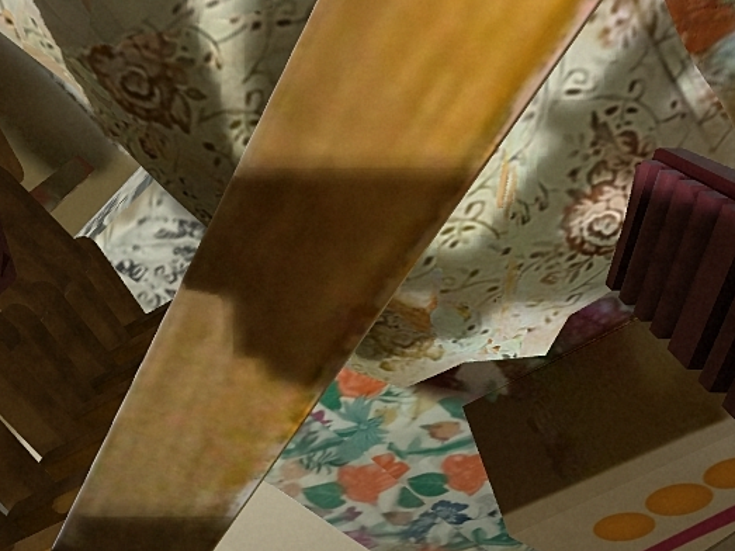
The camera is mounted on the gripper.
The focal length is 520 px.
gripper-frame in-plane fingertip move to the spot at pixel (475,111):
1 in right / 1 in up
